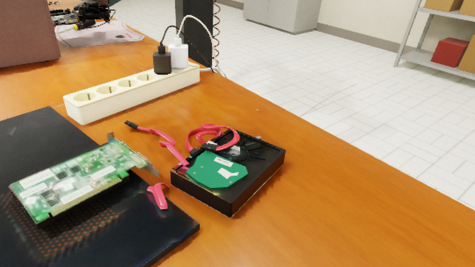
How much length does the white power strip at 86,108 have in centimeters?
29.2
Which sits in front relative to the camera, the green expansion card or the black phone charger at 165,63?
green expansion card
